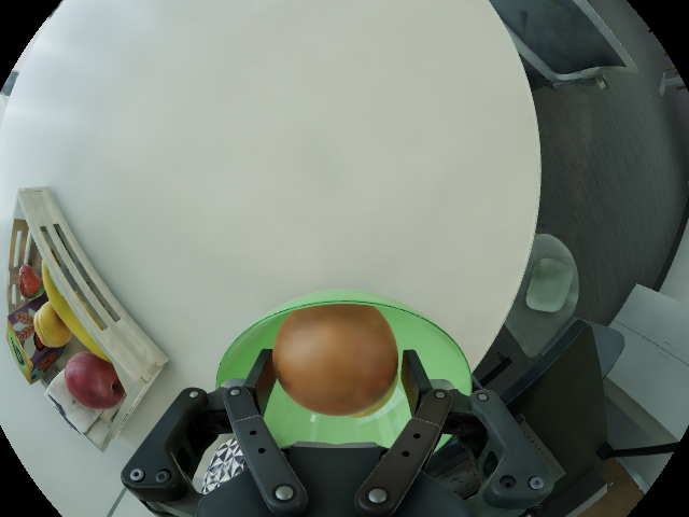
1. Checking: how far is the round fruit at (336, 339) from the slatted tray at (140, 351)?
Best guess: 8.5 inches.
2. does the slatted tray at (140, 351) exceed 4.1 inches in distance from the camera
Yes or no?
Yes
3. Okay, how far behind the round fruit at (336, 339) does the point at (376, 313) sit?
About 0.8 inches further away.
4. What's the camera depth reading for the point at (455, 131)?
Close to 6.9 inches.
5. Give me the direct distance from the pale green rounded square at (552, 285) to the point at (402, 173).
Around 42.2 inches, point to point.
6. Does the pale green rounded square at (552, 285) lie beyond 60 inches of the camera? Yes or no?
No
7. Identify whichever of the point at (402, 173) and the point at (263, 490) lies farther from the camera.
The point at (402, 173), by depth.
